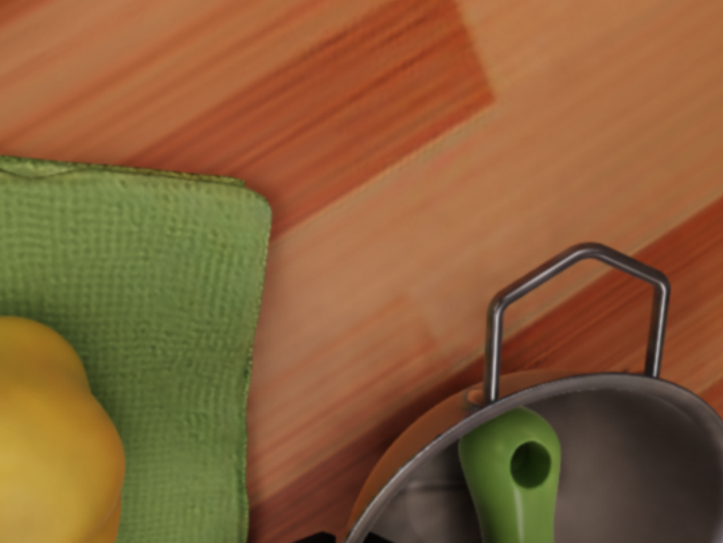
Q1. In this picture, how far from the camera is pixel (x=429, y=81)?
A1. About 14.0 cm

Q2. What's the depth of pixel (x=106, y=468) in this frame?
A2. About 9.3 cm

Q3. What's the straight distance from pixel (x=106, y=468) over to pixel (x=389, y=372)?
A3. About 8.3 cm

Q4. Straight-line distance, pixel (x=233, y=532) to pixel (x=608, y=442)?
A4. About 9.9 cm

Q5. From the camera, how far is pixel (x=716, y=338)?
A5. About 19.4 cm

